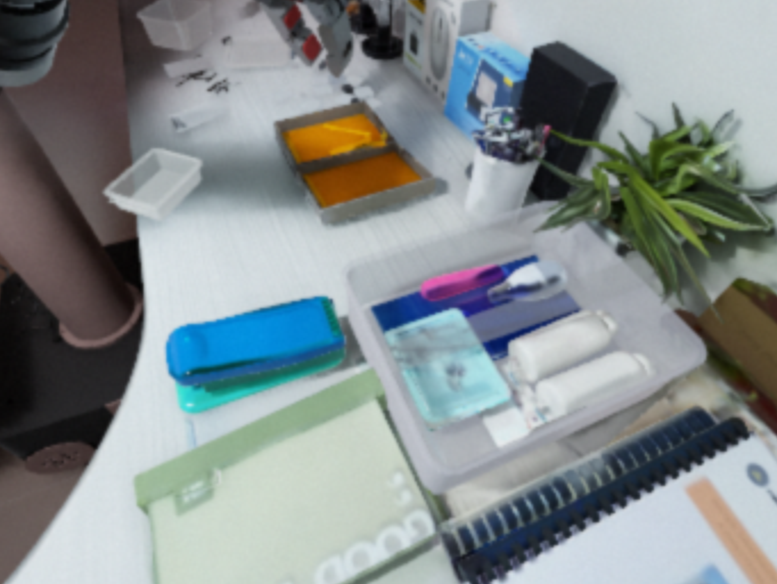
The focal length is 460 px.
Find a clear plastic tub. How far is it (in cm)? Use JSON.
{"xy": [178, 14], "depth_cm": 108.8}
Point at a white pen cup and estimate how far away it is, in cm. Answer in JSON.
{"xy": [495, 188], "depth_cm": 60.0}
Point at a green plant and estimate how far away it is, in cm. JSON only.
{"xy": [659, 206], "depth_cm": 44.4}
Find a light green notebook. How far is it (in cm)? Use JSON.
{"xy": [224, 541], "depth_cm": 36.8}
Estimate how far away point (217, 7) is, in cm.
119.5
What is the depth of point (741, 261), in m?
0.493
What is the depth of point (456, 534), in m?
0.383
